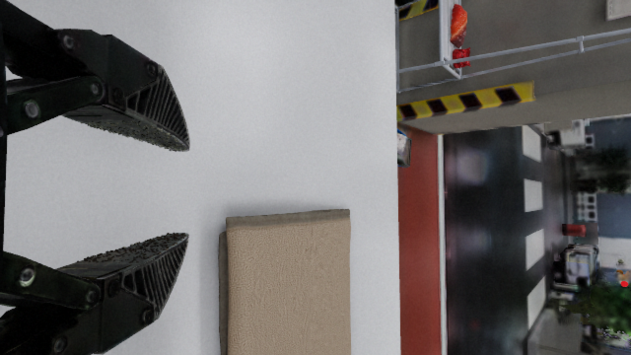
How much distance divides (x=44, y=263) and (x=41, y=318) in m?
0.171

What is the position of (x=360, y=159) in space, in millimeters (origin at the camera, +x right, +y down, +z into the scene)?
(67, -27, 536)

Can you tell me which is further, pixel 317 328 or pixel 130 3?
pixel 317 328

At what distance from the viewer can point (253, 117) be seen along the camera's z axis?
0.380m

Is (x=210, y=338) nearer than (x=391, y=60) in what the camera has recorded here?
Yes

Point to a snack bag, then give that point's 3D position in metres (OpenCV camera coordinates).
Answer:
[461, 32], at (0.755, -0.749, 1.851)

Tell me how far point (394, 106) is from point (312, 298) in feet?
1.204

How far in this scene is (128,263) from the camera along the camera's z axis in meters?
0.138

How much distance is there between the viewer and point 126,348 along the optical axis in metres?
0.275

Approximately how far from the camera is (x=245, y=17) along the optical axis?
0.375 meters

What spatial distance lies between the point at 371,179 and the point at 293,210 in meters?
0.180

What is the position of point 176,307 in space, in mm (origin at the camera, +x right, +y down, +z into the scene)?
(-119, 111, 307)

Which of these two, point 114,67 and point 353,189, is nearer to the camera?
point 114,67

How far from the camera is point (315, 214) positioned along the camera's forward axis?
421 millimetres

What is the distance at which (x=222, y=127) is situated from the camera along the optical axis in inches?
13.73

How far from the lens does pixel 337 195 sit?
490 mm

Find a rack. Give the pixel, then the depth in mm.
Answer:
(443,36), 1741 mm

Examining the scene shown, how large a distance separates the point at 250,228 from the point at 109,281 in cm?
22.1

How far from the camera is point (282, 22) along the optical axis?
417 mm
